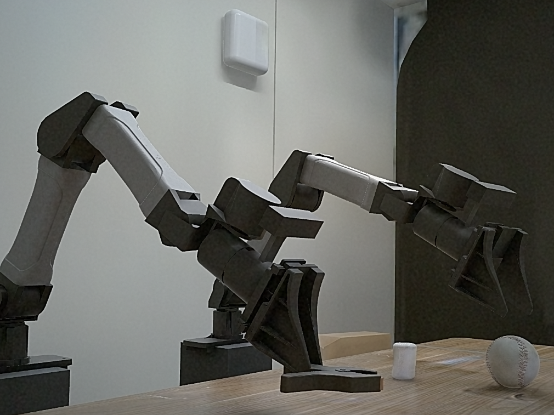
Now find how far the white ball at (508, 361) is from the black spring clamp at (350, 376).
[A] 155mm
[B] 334mm
[B]
Looking at this photo, what's the depth of the black spring clamp at (350, 376)?
[A] 2025mm
[B] 3523mm
[C] 669mm
[D] 1164mm
[C]
depth of the spot at (77, 170)
[A] 949mm
[B] 5312mm
[C] 2991mm
[D] 1684mm
[A]
